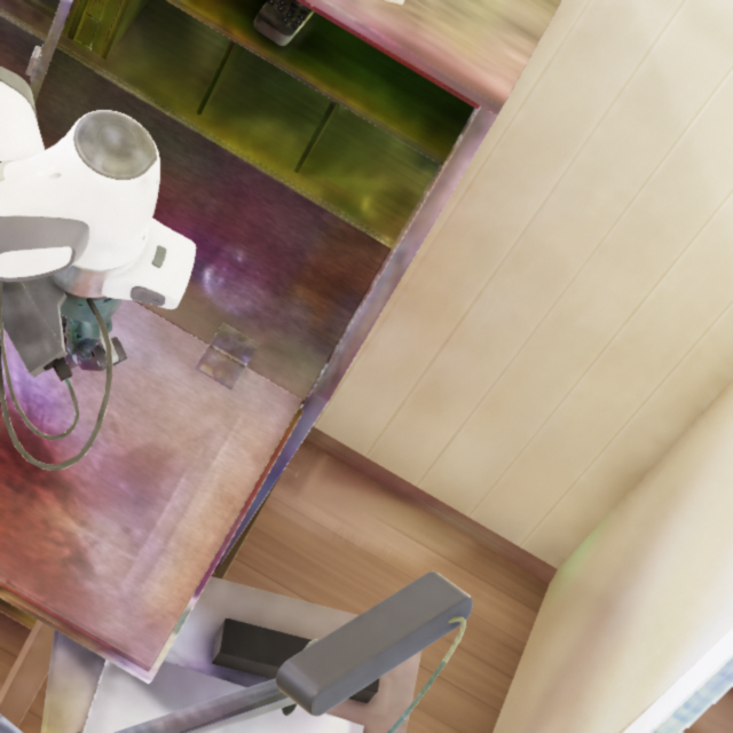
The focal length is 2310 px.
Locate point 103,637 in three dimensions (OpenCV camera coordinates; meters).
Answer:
(-0.237, 0.244, 2.084)

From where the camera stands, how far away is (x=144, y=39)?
242.9 cm

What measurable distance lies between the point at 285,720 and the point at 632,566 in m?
0.536

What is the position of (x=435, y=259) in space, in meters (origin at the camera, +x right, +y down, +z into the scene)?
(0.086, -0.133, 2.859)

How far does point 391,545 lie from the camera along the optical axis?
318.1 cm

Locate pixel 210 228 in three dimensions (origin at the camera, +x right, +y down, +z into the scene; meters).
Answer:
(-0.158, -0.140, 2.337)

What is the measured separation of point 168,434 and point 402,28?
17.68 inches

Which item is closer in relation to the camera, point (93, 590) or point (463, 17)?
point (93, 590)

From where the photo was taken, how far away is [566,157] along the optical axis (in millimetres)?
2641

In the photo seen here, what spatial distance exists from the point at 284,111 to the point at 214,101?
0.077 meters

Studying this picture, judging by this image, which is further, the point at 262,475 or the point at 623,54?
the point at 623,54

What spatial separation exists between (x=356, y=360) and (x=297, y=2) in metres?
0.833

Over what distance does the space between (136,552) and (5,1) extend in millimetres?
628

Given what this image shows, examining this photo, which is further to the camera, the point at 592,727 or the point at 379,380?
the point at 379,380

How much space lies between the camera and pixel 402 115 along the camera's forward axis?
7.608 feet

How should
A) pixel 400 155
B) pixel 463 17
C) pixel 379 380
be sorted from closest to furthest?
pixel 463 17 < pixel 400 155 < pixel 379 380

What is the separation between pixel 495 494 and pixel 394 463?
14.9 centimetres

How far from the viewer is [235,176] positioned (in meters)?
2.382

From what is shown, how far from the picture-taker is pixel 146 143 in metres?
1.875

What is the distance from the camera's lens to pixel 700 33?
7.972ft

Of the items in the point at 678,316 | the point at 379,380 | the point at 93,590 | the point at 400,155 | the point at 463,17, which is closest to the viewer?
the point at 93,590

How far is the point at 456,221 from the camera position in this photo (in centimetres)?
279.3

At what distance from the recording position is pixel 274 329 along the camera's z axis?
2.301 m
